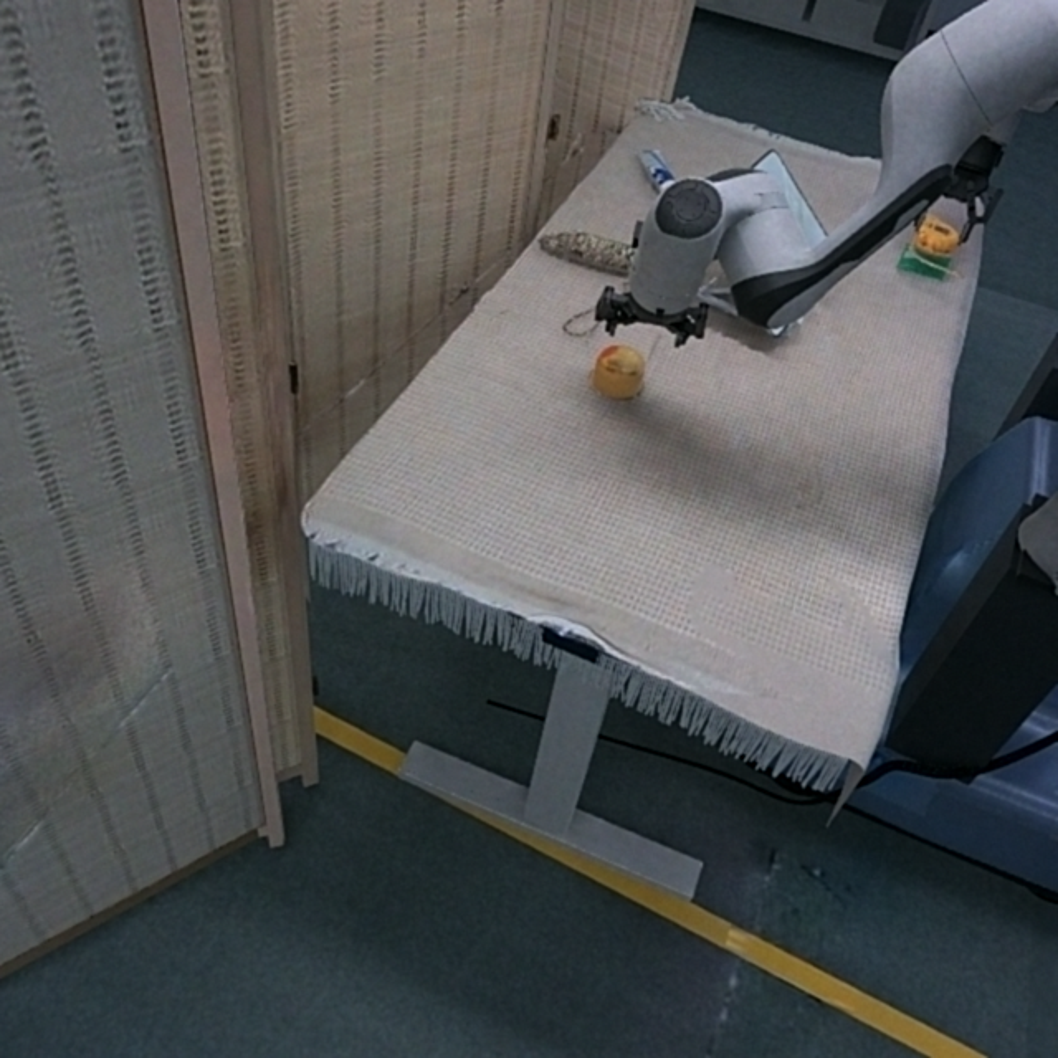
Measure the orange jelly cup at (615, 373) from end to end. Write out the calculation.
Physical size ≈ 8.3 cm
Edge pixels: (588, 373), (644, 373)
Apparent size = 644 - 588 = 56 px
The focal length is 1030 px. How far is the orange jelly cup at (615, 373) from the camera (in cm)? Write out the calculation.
Distance from the camera = focal length * physical size / apparent size = 1030 * 8.3 / 56 = 152.7 cm
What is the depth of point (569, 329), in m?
1.572
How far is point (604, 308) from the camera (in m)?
1.338
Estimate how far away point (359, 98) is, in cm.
148.7
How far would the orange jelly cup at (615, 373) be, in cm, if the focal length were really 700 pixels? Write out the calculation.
Distance from the camera = focal length * physical size / apparent size = 700 * 8.3 / 56 = 103.8 cm
